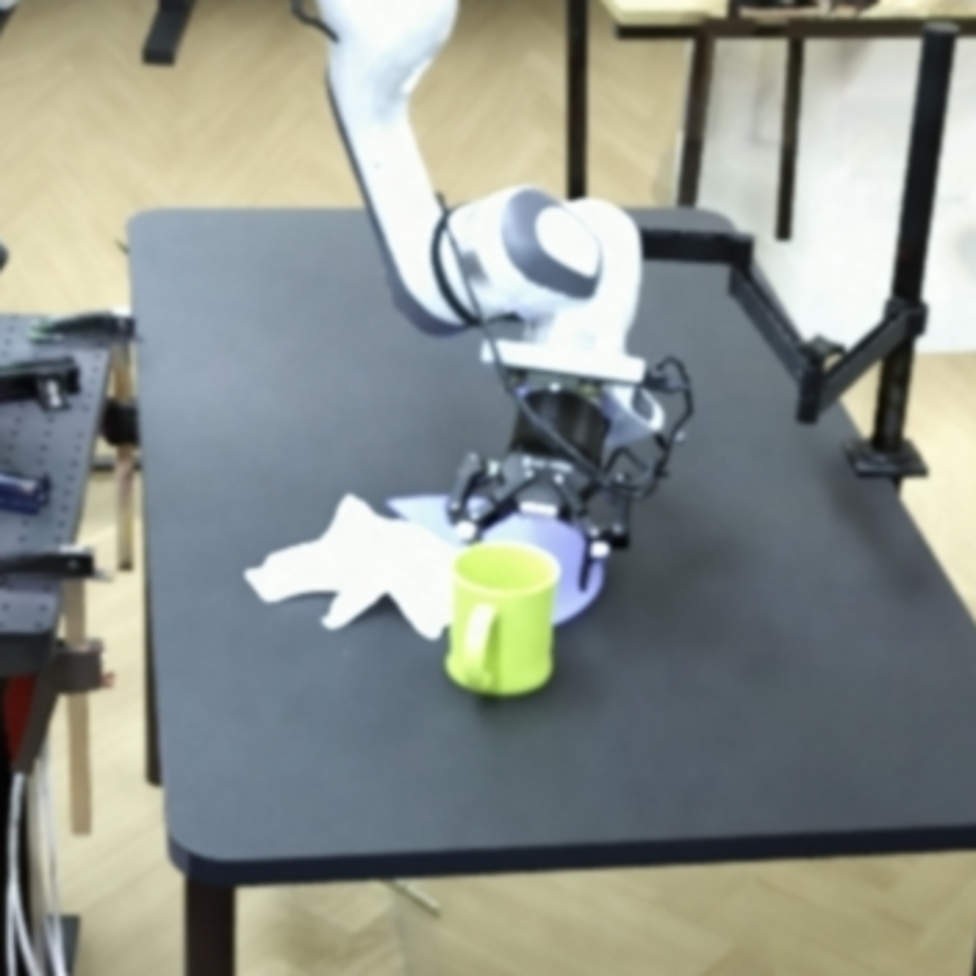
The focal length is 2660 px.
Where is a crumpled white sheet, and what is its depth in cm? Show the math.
Pixel: (414, 575)
Endpoints: (334, 626), (381, 518)
Span in pixels = √((381 - 334)² + (626 - 518)²) = 118 px
True span ≈ 10.2 cm
Depth = focal length · true span / span in pixels = 2660 · 10.2 / 118 = 229.9 cm
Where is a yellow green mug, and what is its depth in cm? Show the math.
Pixel: (481, 600)
Endpoints: (499, 695), (504, 543)
Span in pixels = √((504 - 499)² + (695 - 543)²) = 152 px
True span ≈ 12.6 cm
Depth = focal length · true span / span in pixels = 2660 · 12.6 / 152 = 220.5 cm
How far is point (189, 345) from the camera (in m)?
2.69
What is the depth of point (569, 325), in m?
2.22
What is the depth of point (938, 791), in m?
2.04
